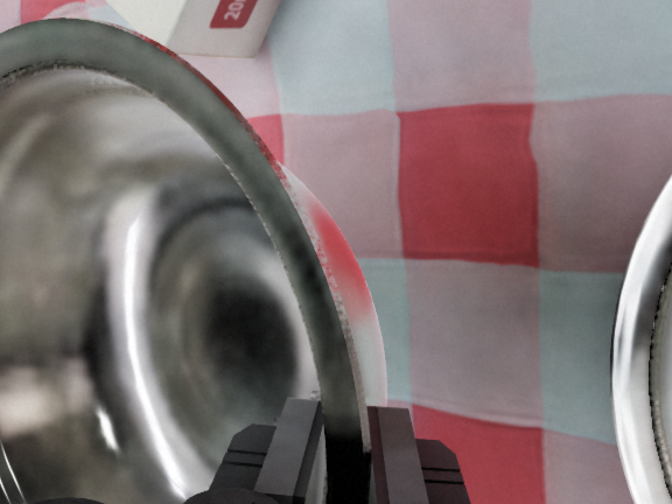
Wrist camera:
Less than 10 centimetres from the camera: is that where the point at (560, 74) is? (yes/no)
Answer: No
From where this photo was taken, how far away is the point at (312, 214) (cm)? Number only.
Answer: 16
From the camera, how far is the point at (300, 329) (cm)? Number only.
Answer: 20
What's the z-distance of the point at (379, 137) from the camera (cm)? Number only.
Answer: 26
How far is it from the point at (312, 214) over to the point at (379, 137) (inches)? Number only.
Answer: 4
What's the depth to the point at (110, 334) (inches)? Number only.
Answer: 9
